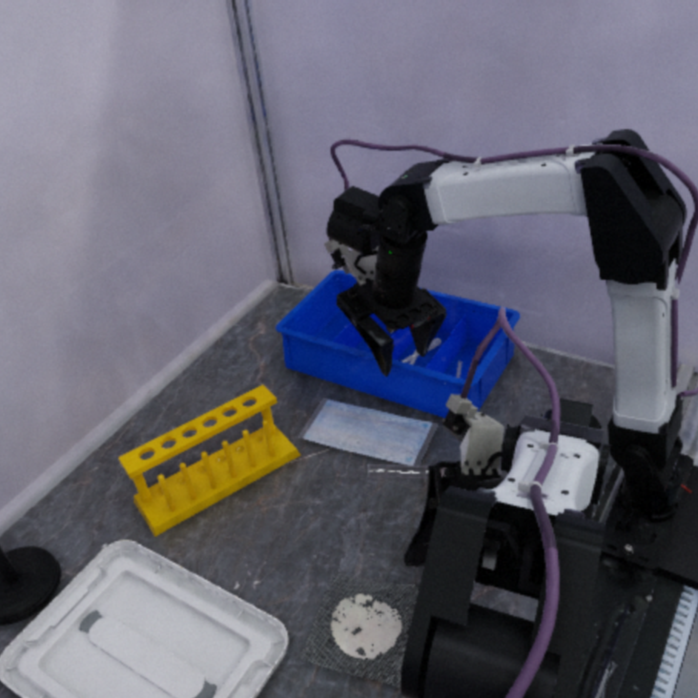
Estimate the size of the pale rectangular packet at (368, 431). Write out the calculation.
Real size ≈ 19.0 cm
Edge pixels: (309, 418), (428, 445)
Apparent size = sqrt((428 - 309)^2 + (445 - 418)^2) = 122 px
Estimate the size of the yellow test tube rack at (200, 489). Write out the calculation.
Real size ≈ 22.8 cm
Edge pixels: (134, 498), (276, 426)
Apparent size = sqrt((276 - 134)^2 + (498 - 426)^2) = 159 px
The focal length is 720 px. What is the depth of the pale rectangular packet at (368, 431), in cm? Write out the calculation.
Distance = focal length * real size / apparent size = 720 * 19.0 / 122 = 112.1 cm
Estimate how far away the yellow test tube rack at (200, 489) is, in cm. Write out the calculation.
Distance = focal length * real size / apparent size = 720 * 22.8 / 159 = 103.2 cm
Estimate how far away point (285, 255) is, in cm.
142.9
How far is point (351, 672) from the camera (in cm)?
79.1
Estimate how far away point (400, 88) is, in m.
1.103
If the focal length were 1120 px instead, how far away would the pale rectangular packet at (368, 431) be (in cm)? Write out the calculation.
Distance = focal length * real size / apparent size = 1120 * 19.0 / 122 = 174.4 cm
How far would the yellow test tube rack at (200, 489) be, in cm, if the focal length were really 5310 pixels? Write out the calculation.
Distance = focal length * real size / apparent size = 5310 * 22.8 / 159 = 761.4 cm
